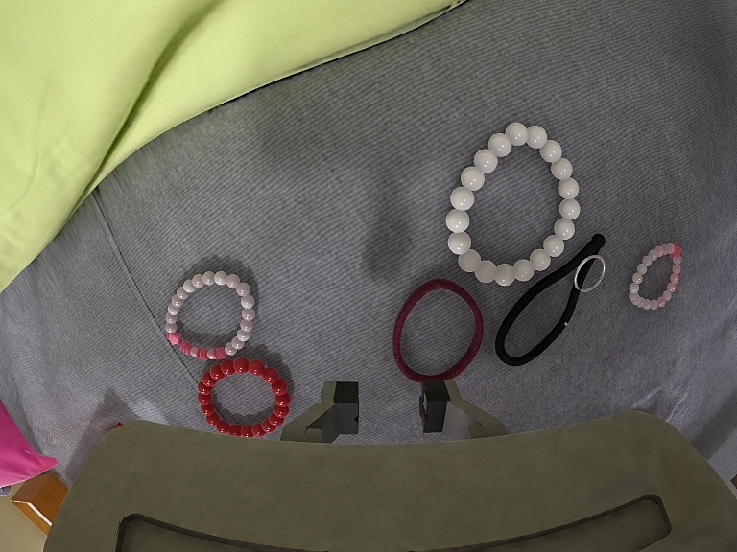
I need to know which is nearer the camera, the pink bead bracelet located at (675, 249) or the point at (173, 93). Between the pink bead bracelet located at (675, 249) and the point at (173, 93), the one that comes first in depth is the point at (173, 93).
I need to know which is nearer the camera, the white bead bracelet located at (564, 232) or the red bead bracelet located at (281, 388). Between the white bead bracelet located at (564, 232) and the red bead bracelet located at (281, 388), the one that comes first in depth is the white bead bracelet.
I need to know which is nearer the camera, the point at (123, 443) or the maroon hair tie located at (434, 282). Between the point at (123, 443) and the maroon hair tie located at (434, 282), the one that comes first in depth is the point at (123, 443).
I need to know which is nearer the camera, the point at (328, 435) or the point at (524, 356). Between the point at (328, 435) and the point at (524, 356), the one that comes first in depth is the point at (328, 435).
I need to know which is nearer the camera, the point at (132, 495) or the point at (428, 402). Between the point at (132, 495) and the point at (428, 402), the one that comes first in depth is the point at (132, 495).
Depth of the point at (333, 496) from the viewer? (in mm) The point at (333, 496) has a depth from the camera of 72 mm.
